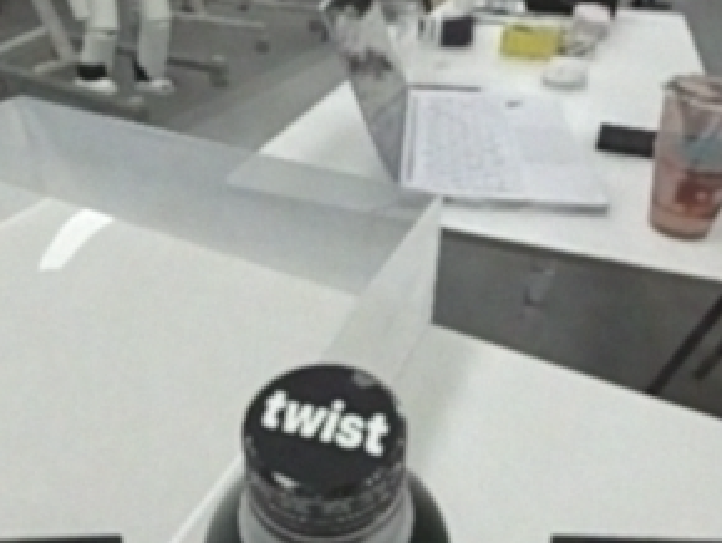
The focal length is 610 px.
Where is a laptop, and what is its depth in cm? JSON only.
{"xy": [494, 158], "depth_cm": 77.5}
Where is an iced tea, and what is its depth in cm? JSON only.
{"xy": [718, 153], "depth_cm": 56.8}
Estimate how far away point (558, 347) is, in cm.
146.1
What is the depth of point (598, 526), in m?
0.25
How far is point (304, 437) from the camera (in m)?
0.13
